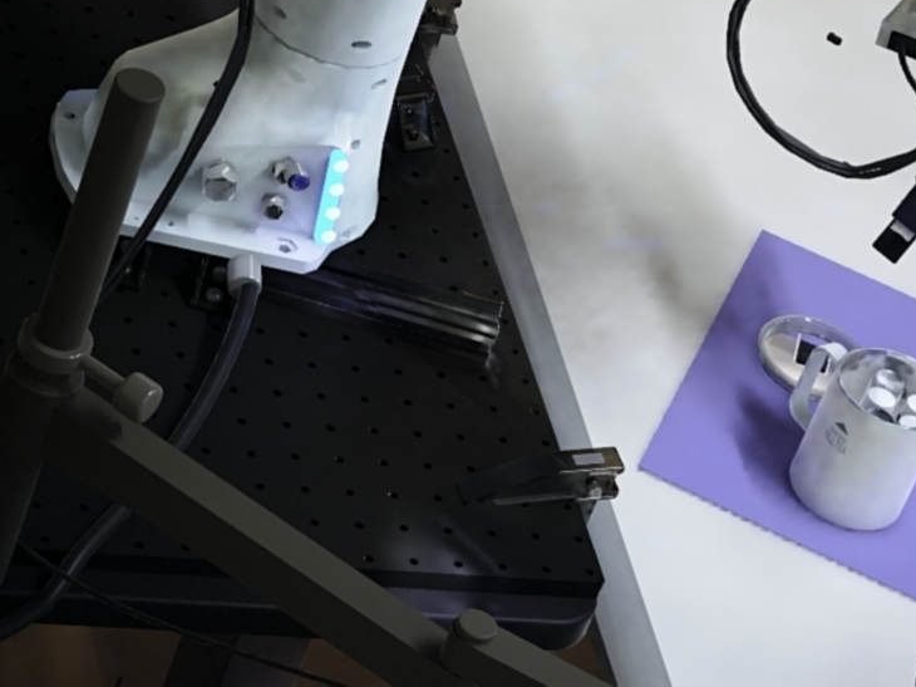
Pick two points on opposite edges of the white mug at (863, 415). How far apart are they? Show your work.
True span ≈ 12.7 cm
Edges: (816, 513), (895, 350)
Span in the image = sqrt((895 - 816)^2 + (513 - 350)^2) = 181 px
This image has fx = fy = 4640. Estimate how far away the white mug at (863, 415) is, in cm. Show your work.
Depth = focal length * true span / span in the image = 4640 * 12.7 / 181 = 325.6 cm
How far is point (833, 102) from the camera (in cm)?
365.9
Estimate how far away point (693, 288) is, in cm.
341.3
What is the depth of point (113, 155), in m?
2.579
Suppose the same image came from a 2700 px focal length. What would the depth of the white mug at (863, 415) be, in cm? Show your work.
Depth = focal length * true span / span in the image = 2700 * 12.7 / 181 = 189.4 cm
